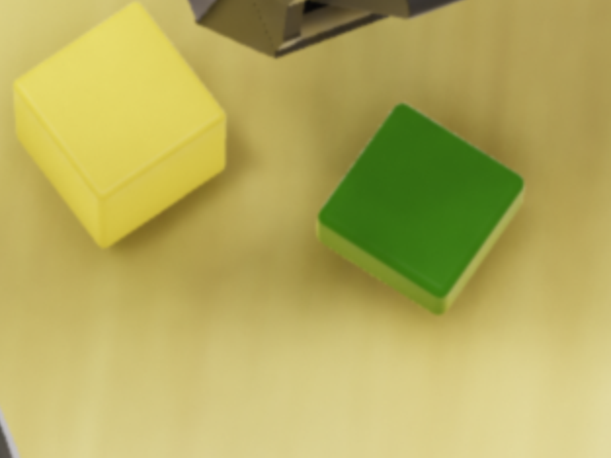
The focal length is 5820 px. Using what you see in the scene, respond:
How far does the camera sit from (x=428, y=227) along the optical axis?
1.16m

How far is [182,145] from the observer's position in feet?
3.77

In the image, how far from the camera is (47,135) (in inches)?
45.27

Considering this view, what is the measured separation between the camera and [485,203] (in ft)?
3.81

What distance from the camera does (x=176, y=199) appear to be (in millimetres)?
1174

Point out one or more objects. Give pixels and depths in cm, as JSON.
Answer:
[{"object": "green cube block", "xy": [442, 193], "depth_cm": 116.1}, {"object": "yellow cube block", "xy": [98, 154], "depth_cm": 114.6}]

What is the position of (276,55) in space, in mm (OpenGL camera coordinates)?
(-5, 31, -1032)

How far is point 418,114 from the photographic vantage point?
45.96 inches

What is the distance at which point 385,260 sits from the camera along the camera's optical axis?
115.7cm

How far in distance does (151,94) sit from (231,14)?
10.6 cm

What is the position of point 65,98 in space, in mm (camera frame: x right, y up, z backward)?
(-47, 26, -1150)

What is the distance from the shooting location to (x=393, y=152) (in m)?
1.16
